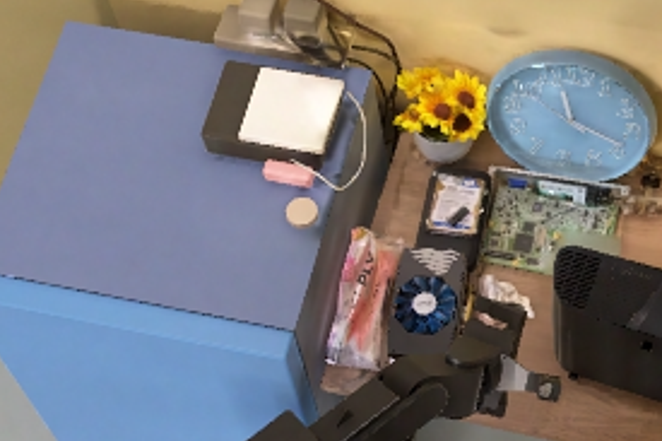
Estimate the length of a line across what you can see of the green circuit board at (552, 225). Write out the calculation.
Physical size: about 19.7 cm
Endpoints: (491, 216), (620, 235)
Apparent size = sqrt((620 - 491)^2 + (235 - 216)^2) = 130 px
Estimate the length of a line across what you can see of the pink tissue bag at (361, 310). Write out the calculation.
Physical size: about 21.2 cm
Endpoints: (352, 365), (375, 231)
Apparent size = sqrt((375 - 352)^2 + (365 - 231)^2) = 136 px
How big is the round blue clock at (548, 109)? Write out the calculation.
Physical size: about 25.1 cm
Endpoints: (486, 100), (656, 127)
Apparent size = sqrt((656 - 486)^2 + (127 - 100)^2) = 172 px
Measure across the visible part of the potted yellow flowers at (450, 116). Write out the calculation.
Physical size: about 12.1 cm
Endpoints: (404, 112), (483, 120)
Apparent size = sqrt((483 - 404)^2 + (120 - 112)^2) = 79 px
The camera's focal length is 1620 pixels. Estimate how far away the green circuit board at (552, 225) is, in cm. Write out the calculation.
Distance = focal length * physical size / apparent size = 1620 * 19.7 / 130 = 245.5 cm
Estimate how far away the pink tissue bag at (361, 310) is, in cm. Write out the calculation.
Distance = focal length * physical size / apparent size = 1620 * 21.2 / 136 = 252.5 cm
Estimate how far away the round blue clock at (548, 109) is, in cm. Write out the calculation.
Distance = focal length * physical size / apparent size = 1620 * 25.1 / 172 = 236.4 cm
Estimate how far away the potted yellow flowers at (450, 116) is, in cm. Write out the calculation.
Distance = focal length * physical size / apparent size = 1620 * 12.1 / 79 = 248.1 cm
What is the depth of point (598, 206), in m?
2.44
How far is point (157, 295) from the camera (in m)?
2.23
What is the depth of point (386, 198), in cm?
249.1
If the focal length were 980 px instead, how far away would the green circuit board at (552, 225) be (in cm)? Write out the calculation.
Distance = focal length * physical size / apparent size = 980 * 19.7 / 130 = 148.5 cm
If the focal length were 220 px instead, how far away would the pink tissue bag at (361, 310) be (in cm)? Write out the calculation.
Distance = focal length * physical size / apparent size = 220 * 21.2 / 136 = 34.3 cm
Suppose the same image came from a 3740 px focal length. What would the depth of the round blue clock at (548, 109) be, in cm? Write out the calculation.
Distance = focal length * physical size / apparent size = 3740 * 25.1 / 172 = 545.8 cm
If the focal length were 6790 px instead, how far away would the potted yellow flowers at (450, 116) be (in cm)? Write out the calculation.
Distance = focal length * physical size / apparent size = 6790 * 12.1 / 79 = 1040.0 cm
